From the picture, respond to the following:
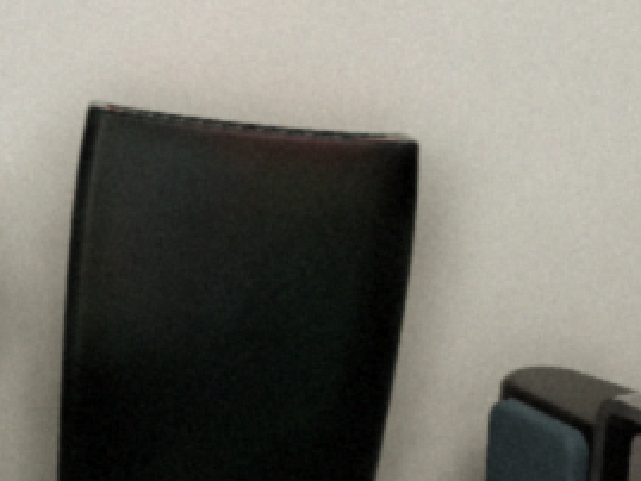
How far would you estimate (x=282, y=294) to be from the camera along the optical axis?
0.193 meters

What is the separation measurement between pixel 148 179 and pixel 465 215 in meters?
0.063

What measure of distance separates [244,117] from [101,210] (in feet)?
0.140

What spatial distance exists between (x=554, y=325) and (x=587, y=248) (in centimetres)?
1.4

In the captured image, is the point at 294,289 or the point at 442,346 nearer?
the point at 294,289

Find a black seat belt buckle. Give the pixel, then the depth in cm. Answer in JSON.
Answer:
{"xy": [241, 458], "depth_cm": 19.7}

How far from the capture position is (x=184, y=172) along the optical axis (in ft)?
0.624

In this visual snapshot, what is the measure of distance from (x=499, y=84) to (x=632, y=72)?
0.023 metres

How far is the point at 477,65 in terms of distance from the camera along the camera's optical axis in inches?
9.00

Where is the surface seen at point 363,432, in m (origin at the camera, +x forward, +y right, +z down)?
(0.198, 0.006, 0.028)

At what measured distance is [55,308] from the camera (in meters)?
0.222

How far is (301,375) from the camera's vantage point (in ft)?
0.641

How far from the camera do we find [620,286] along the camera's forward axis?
23.3cm

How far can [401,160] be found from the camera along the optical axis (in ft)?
0.636

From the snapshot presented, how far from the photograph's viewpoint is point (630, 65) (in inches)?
9.12

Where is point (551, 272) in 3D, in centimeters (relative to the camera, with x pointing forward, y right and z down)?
(23.1, 3.9, 0.5)

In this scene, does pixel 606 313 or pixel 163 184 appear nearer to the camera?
pixel 163 184
